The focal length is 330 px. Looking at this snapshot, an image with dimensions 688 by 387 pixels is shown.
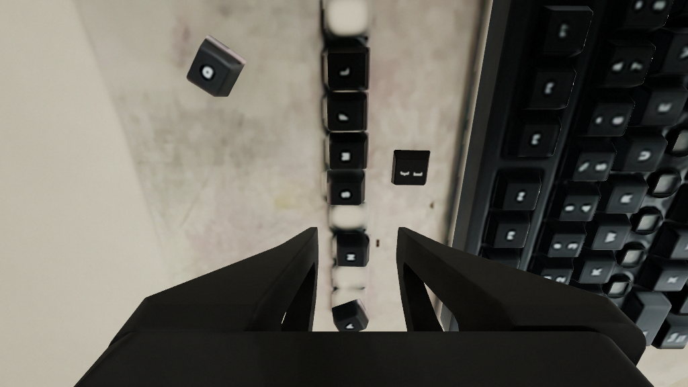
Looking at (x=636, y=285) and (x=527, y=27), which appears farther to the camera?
(x=636, y=285)

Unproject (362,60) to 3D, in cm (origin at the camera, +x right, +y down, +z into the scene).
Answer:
(0.7, -5.3, 13.2)

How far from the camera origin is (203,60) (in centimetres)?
12.9

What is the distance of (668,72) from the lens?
120mm

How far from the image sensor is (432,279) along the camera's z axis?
0.265 feet

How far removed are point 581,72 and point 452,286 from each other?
0.11 m

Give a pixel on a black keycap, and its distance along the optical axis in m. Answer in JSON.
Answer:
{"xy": [416, 164], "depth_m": 0.151}

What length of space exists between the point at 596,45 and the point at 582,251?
0.307ft

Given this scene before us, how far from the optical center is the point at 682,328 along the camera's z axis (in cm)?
17.3

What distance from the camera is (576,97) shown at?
0.427ft

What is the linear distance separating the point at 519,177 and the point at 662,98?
5.6 cm

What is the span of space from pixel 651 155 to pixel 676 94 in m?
0.02

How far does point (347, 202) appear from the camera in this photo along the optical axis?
155 millimetres

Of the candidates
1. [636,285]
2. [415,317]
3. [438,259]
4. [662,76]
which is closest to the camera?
[438,259]

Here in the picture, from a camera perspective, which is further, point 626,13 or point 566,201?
point 566,201

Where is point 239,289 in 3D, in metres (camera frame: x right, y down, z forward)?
(-0.018, 0.016, 0.055)

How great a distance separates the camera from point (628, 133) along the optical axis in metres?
0.14

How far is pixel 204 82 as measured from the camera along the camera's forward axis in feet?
0.43
